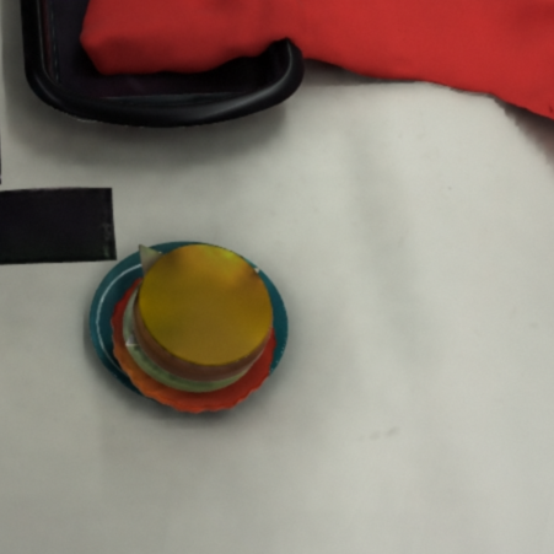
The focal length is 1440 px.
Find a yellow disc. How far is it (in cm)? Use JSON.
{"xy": [225, 322], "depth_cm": 68.0}
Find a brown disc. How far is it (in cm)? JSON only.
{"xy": [159, 358], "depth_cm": 66.7}
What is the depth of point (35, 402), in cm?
69.7
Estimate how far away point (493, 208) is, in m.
0.80
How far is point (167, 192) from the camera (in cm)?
78.2
